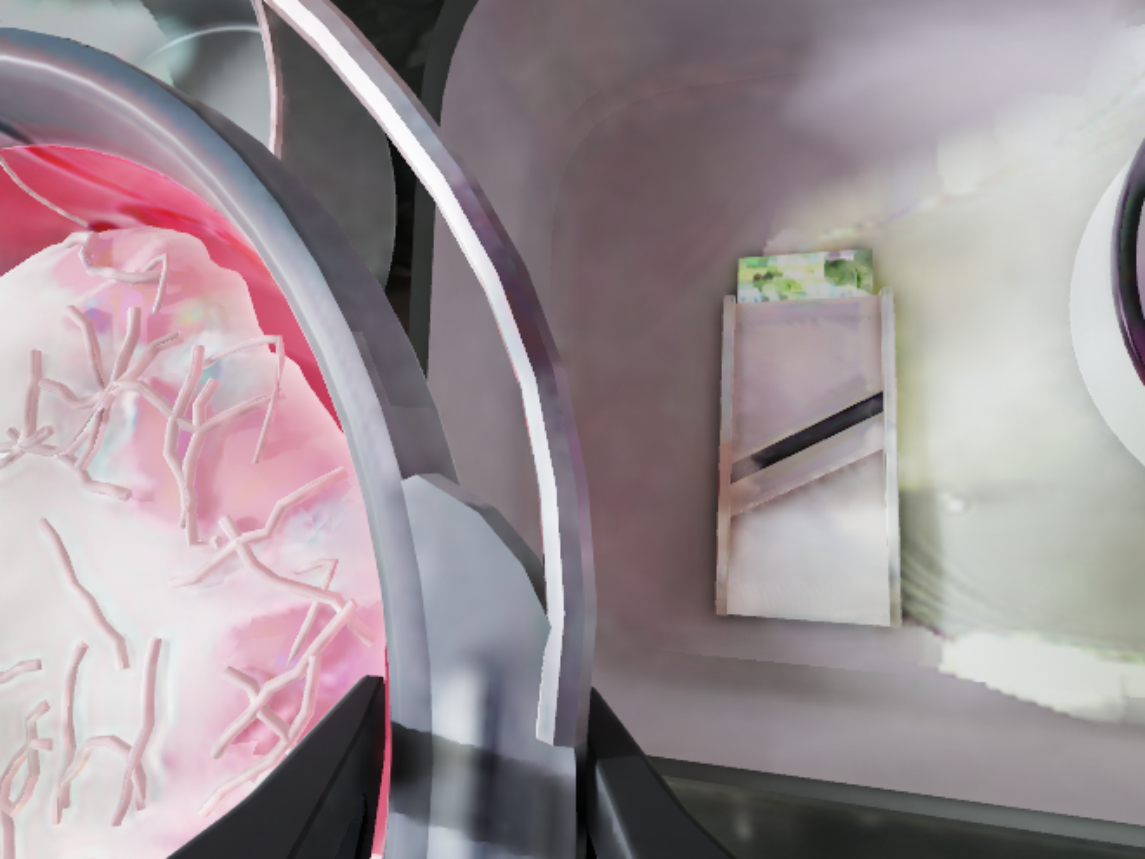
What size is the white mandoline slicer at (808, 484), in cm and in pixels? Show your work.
True size: about 19.4 cm
Endpoints: (808, 253), (808, 620)
Size in the image = 620 - 253 = 367 px
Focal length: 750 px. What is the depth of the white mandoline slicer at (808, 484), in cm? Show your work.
Distance from the camera = focal length * true size / size in the image = 750 * 19.4 / 367 = 39.6 cm
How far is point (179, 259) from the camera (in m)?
0.150
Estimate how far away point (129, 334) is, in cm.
14.0
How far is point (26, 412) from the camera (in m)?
0.145
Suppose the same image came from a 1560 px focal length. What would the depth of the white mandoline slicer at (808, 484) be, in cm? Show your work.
Distance from the camera = focal length * true size / size in the image = 1560 * 19.4 / 367 = 82.5 cm
